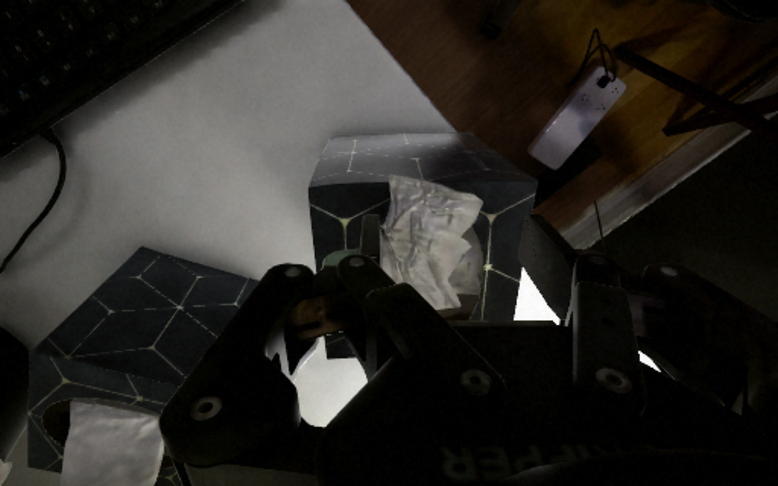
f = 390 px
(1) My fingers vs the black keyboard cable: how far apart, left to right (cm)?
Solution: 29.1 centimetres to the left.
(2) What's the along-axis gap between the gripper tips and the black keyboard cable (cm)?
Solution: 12.7 centimetres.
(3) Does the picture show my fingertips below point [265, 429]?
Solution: No.
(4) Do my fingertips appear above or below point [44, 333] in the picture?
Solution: Above.
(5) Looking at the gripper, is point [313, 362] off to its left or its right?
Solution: Left.
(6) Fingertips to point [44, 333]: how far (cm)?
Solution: 42.3 centimetres.
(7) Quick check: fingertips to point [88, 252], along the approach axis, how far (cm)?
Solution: 15.3 centimetres.
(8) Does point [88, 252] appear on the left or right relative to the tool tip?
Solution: Left.
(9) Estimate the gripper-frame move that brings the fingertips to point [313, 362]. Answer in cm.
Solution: 10.0 centimetres to the left; 22.6 centimetres down; 15.6 centimetres forward.
